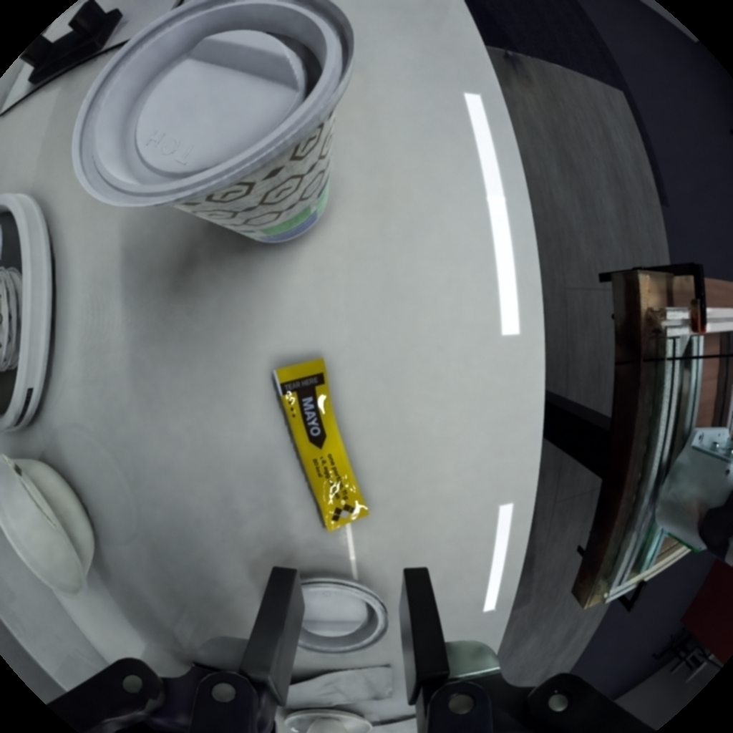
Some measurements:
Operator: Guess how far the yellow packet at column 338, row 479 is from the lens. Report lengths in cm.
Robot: About 18.8 cm
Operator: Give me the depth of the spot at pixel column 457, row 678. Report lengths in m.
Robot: About 0.043 m
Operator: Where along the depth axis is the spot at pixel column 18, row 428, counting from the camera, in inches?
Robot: About 6.6 in
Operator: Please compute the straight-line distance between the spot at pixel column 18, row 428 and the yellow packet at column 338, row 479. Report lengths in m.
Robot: About 0.309 m
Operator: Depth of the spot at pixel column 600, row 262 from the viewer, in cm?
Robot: About 103.1 cm
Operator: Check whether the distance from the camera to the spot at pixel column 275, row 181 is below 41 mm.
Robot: No
